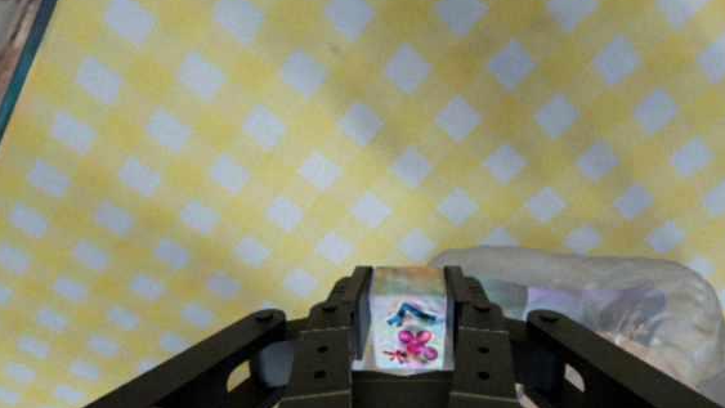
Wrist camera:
- Has the small block at pixel (411, 300) got more than 20 cm of space between it and the camera?
- no
- Has the point at (216, 117) got more than 75 cm of space between it and the camera?
- no
- Has the point at (250, 151) got more than 43 cm of space between it and the camera?
- no
- Has the point at (465, 115) got more than 20 cm of space between it and the camera?
- yes
- Has the point at (411, 321) got more than 6 cm of space between it and the camera?
- yes
- Has the point at (98, 267) got more than 82 cm of space between it and the camera?
- no
- Quick one: depth of the point at (666, 3)? Measure in cm.
- 22.8 cm
